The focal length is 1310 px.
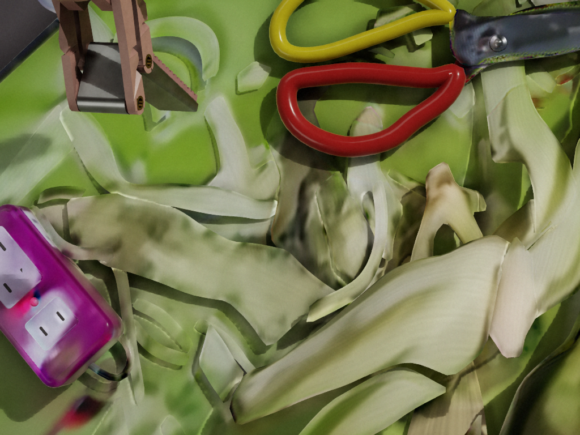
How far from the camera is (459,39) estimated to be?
0.730 meters

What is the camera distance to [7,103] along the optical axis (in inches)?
30.44

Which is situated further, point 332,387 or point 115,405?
point 115,405

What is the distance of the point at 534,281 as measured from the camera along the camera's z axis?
67.4cm

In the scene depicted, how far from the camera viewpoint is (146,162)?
0.760m

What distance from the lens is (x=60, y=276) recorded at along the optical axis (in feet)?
2.390

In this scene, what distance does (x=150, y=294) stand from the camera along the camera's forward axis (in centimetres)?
75.2

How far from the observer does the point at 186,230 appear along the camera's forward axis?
745 mm

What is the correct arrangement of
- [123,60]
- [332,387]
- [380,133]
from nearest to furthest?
[123,60]
[332,387]
[380,133]

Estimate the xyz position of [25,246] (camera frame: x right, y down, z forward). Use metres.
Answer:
(-0.148, 0.016, 0.732)

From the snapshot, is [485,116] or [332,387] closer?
[332,387]

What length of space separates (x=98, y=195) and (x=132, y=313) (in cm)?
7.1

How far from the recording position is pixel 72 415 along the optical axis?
752 mm

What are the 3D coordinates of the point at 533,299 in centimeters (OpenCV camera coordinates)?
(12.5, 4.2, 67.3)

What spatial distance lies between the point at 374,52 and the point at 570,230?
0.506ft

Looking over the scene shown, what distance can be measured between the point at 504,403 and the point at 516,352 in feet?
0.209

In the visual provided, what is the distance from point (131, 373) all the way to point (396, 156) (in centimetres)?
19.5
